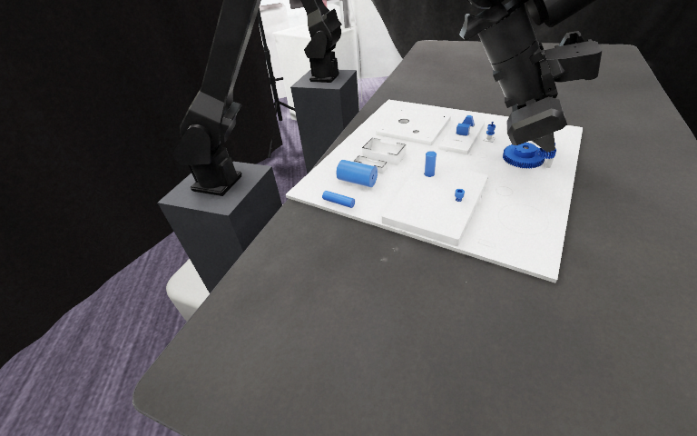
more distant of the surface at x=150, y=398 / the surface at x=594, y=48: the surface at x=594, y=48
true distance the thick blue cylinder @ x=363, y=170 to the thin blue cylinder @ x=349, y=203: 6.2 cm
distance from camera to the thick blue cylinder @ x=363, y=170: 52.4 cm
